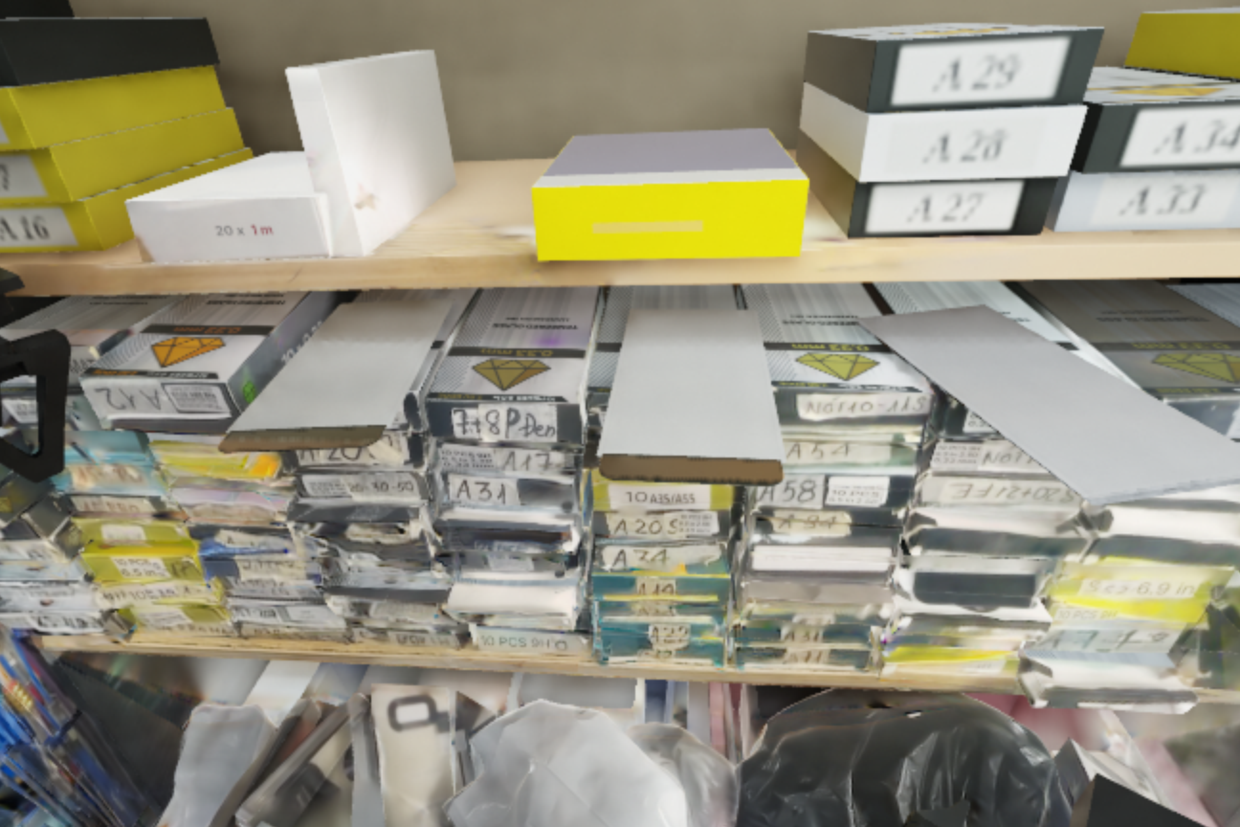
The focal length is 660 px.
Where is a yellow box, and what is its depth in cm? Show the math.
Pixel: (611, 201)
Opposite edges: (532, 196), (807, 192)
Size in the image = √((807 − 532)² + (196 − 192)²) = 275 px
True size ≈ 13.3 cm
Depth = focal length × true size / size in the image = 660 × 13.3 / 275 = 31.9 cm
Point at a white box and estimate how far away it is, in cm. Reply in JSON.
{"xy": [221, 211], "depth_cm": 36.4}
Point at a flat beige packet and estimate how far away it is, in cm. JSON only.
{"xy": [404, 778], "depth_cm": 64.3}
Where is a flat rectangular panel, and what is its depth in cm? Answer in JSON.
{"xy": [370, 341], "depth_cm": 44.7}
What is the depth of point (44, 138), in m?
0.37
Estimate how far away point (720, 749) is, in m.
0.65
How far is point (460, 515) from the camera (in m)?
0.45
